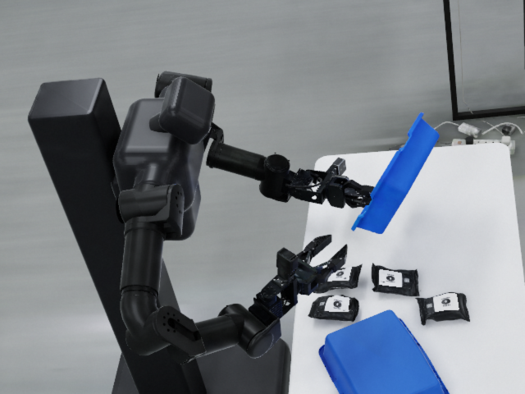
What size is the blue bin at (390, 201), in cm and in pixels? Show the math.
Real size ≈ 33.7 cm
Edge pixels: (366, 230), (430, 125)
Size in pixels = √((430 - 366)² + (230 - 125)²) = 123 px
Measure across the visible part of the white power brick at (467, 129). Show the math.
Real size ≈ 10.0 cm
Edge pixels: (459, 126), (480, 134)
Size in pixels = √((480 - 459)² + (134 - 126)²) = 22 px
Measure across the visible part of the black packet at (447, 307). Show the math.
Real size ≈ 12.4 cm
Edge pixels: (419, 310), (466, 306)
Size in pixels = √((466 - 419)² + (310 - 306)²) = 47 px
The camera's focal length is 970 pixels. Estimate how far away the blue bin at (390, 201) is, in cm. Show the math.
Distance = focal length · real size / size in pixels = 970 · 33.7 / 123 = 265.8 cm
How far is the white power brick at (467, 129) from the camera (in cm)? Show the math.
Distance = focal length · real size / size in pixels = 970 · 10.0 / 22 = 440.9 cm
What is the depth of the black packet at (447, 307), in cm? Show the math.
Distance = focal length · real size / size in pixels = 970 · 12.4 / 47 = 255.9 cm
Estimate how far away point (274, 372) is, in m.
3.170
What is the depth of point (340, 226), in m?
2.870
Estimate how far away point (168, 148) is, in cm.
225.5
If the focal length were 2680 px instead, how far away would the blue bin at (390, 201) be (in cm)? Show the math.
Distance = focal length · real size / size in pixels = 2680 · 33.7 / 123 = 734.3 cm
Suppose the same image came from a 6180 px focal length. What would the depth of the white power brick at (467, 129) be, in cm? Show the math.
Distance = focal length · real size / size in pixels = 6180 · 10.0 / 22 = 2809.1 cm
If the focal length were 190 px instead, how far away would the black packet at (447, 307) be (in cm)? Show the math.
Distance = focal length · real size / size in pixels = 190 · 12.4 / 47 = 50.1 cm
